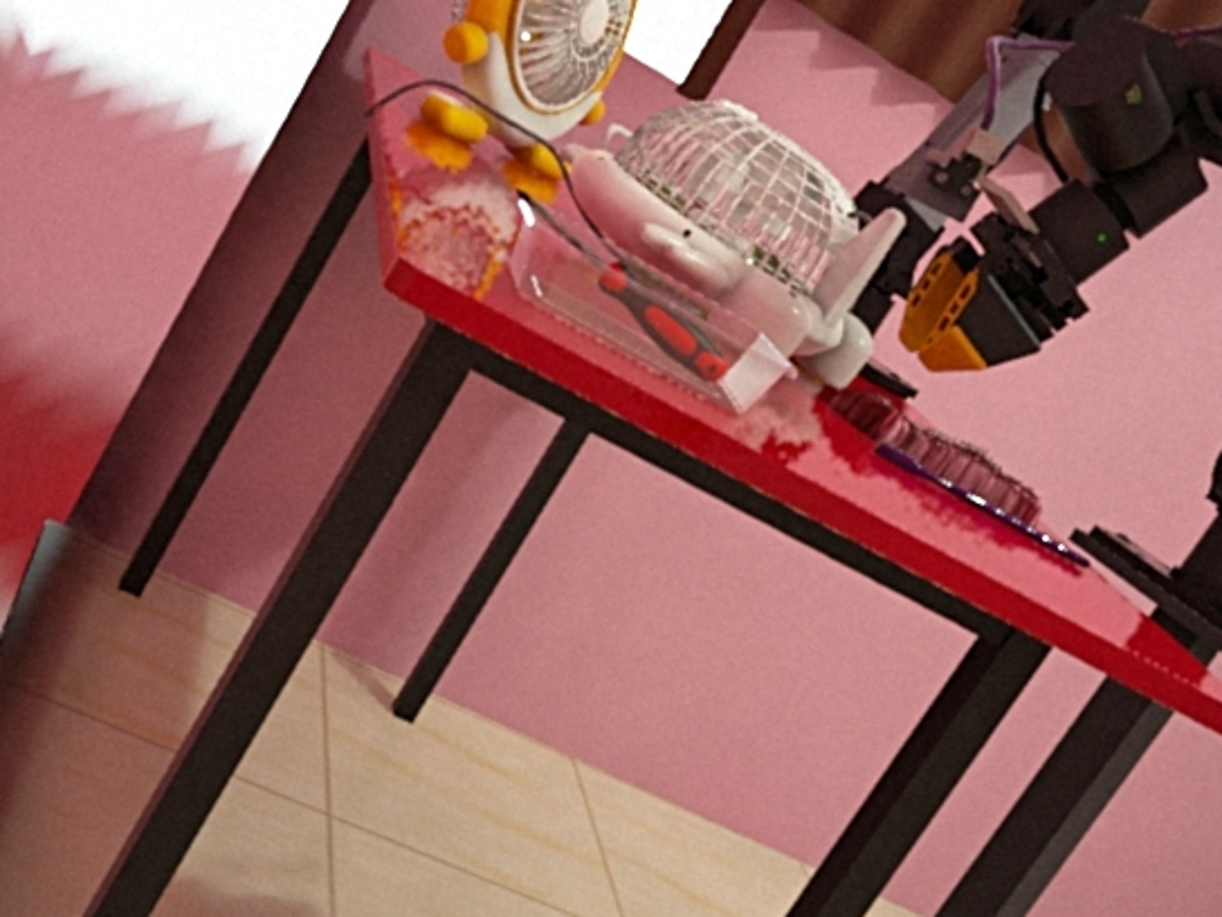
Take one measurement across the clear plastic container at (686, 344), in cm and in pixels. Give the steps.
True span ≈ 16.3 cm
Opposite edges: (516, 240), (770, 385)
Span in the image = √((770 − 516)² + (385 − 240)²) = 292 px
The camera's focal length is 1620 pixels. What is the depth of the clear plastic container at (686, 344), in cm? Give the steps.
Depth = focal length × true span / span in the image = 1620 × 16.3 / 292 = 90.4 cm
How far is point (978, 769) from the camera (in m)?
2.380
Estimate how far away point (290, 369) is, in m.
2.042
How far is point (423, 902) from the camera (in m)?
1.720
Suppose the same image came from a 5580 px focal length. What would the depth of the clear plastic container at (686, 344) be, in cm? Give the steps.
Depth = focal length × true span / span in the image = 5580 × 16.3 / 292 = 311.5 cm
